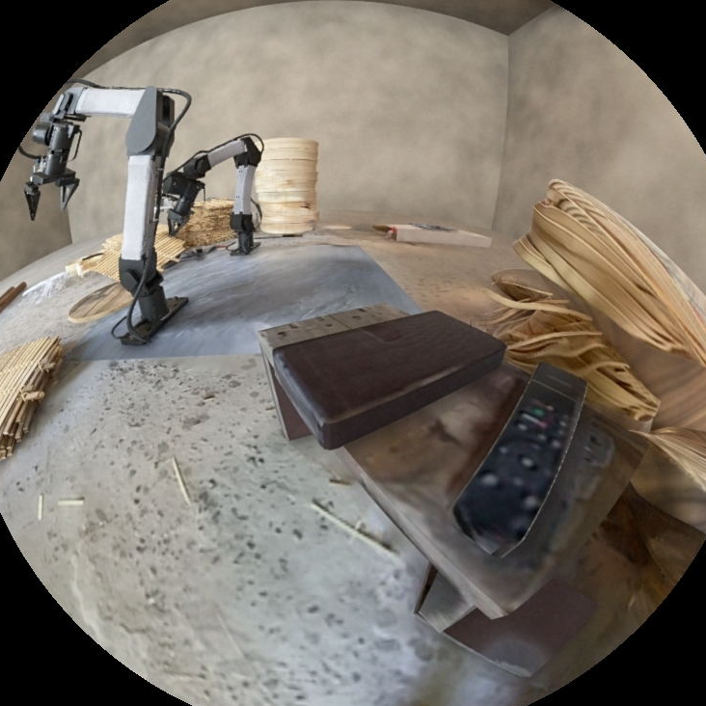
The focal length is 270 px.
dist the round brown wooden board at x=104, y=302 to the black remote control at x=496, y=510? Roughly is fine. Write numbers in words.
Ninety-two centimetres.
Distance from camera to the dark brown rectangular case at x=348, y=382: does it exceed 30 centimetres?
Nope.
Which is at a greater distance from the camera, the spot at pixel x=521, y=292 or the black remote control at x=496, y=510?
The spot at pixel x=521, y=292.
